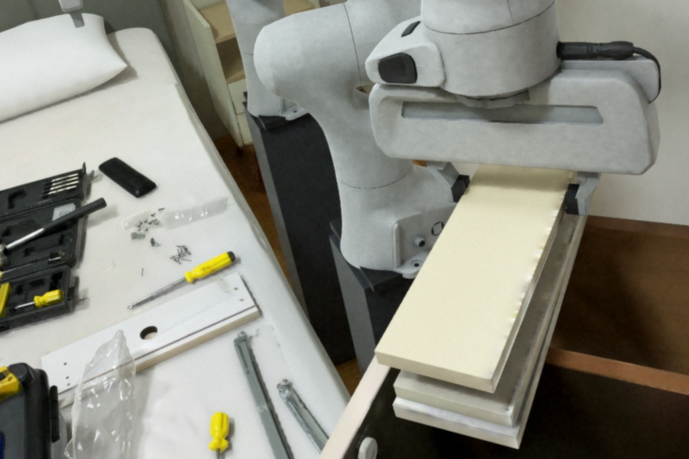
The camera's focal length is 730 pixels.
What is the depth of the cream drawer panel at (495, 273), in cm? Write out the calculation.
Real span ~ 7.8 cm
Edges: (432, 249), (534, 289)
Span in the image = sqrt((534 - 432)**2 + (289 - 249)**2) = 110 px
Depth = focal length * real span / span in the image = 730 * 7.8 / 110 = 51.8 cm
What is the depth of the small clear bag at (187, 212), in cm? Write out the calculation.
Real span ~ 13.2 cm
Edges: (160, 221), (224, 202)
Span in the image = sqrt((224 - 160)**2 + (221 - 202)**2) = 67 px
Depth = focal length * real span / span in the image = 730 * 13.2 / 67 = 143.8 cm
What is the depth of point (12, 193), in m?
1.634
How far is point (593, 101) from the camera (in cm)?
47.0
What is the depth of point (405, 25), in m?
0.550
